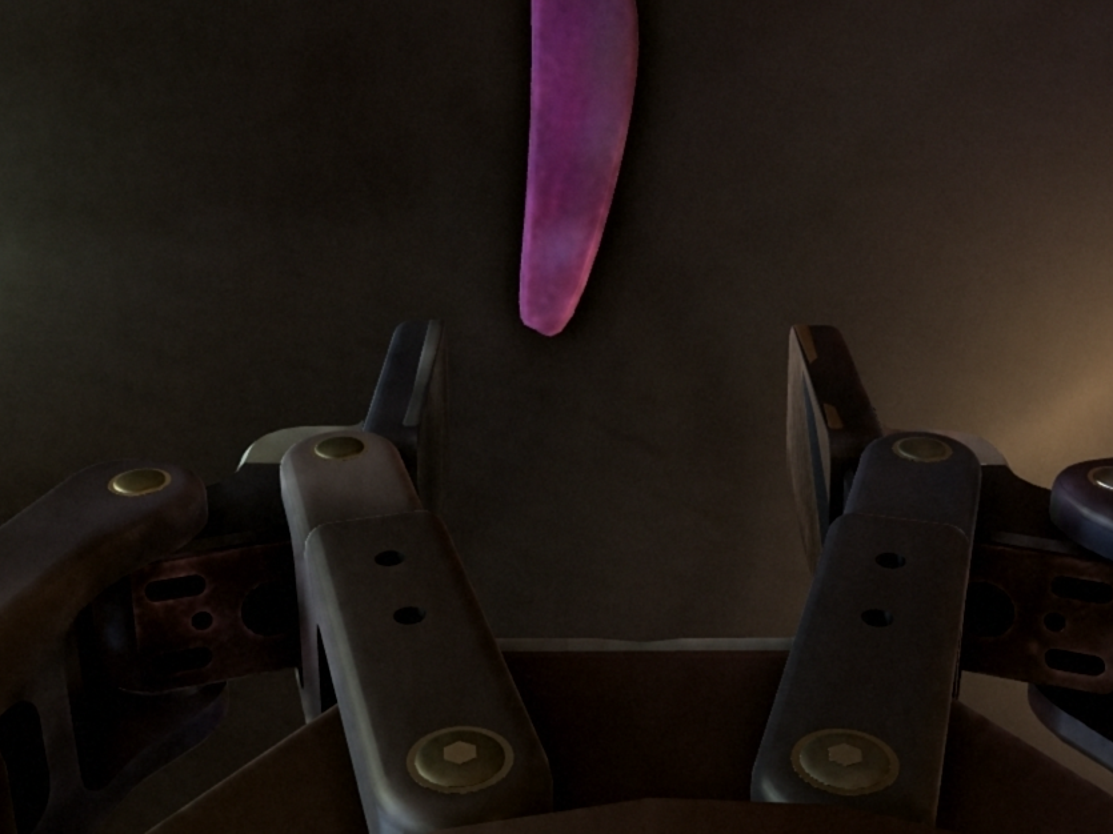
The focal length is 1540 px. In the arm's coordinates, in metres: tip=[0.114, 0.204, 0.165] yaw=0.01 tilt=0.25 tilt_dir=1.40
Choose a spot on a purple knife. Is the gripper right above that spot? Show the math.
Purple knife: at (557, 247)
Spot straight below the gripper: (586, 313)
Gap right in the picture ≈ -0.005 m
Gap up in the picture ≈ 0.014 m
Picture right, in the arm's axes = (cos(yaw), sin(yaw)) = (cos(0.01), sin(0.01)) = (1.000, 0.010)
Picture up, in the arm's axes = (-sin(yaw), cos(yaw)) = (-0.010, 1.000)
Move = gap right × picture right + gap up × picture up = -0.005 × (1.000, 0.010) + 0.014 × (-0.010, 1.000) = (-0.005, 0.014) m
New position = tip + move = (0.114, 0.204) + (-0.005, 0.014) = (0.109, 0.218) m
Length of the move = √((-0.005)² + 0.014²) = 0.015 m
Lined up (within 0.02 m)? 0.015 < 0.02, so yes
